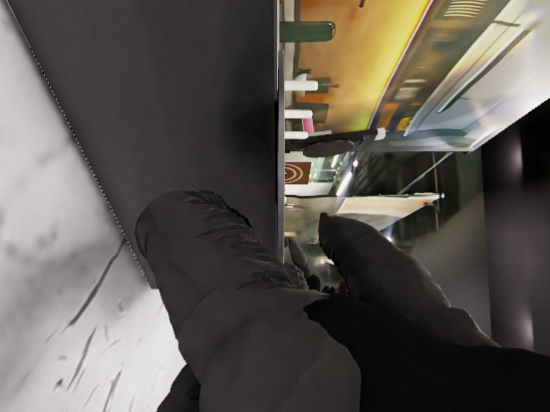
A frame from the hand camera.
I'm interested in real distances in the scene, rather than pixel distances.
A straight line from the spot at <175, 200> to the spot at <387, 64> would be 1213 mm long.
In camera coordinates, the spot at <109, 376> has a depth of 168 mm.
From the lens, the spot at <387, 64> is about 1141 mm away.
The spot at <194, 236> appears at a camera distance of 75 mm.
Measured point to point, the spot at <194, 236> and the spot at <138, 282> are 146 mm apart.
